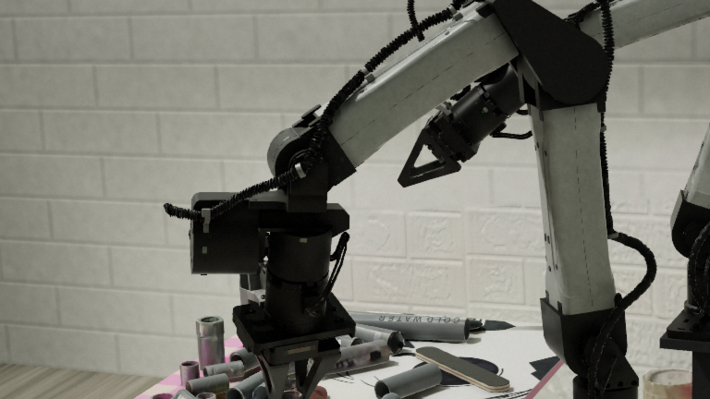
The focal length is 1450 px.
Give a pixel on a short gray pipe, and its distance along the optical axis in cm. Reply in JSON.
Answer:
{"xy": [384, 386], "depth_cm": 161.2}

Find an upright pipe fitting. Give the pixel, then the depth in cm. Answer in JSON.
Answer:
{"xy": [213, 332], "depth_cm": 172.4}

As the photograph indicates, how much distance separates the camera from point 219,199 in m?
1.285

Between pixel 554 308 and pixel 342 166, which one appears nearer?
pixel 342 166

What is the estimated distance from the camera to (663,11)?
5.649ft

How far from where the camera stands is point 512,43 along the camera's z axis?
4.215 feet

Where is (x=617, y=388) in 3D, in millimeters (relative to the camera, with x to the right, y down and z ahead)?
(244, 176, 1354)

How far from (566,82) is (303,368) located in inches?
14.81

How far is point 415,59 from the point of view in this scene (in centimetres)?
128.4

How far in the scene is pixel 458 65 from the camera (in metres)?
1.287

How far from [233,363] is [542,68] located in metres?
0.607

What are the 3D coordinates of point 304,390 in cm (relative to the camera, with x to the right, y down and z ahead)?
(-4.8, 18.3, 139.4)

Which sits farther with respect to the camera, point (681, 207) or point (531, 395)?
point (681, 207)

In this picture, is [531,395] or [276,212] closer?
[276,212]

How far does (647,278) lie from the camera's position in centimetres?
134.8

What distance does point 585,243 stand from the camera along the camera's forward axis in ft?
4.387

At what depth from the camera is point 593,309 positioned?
1342mm

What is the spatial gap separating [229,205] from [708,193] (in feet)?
2.355

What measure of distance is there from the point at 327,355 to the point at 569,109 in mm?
318
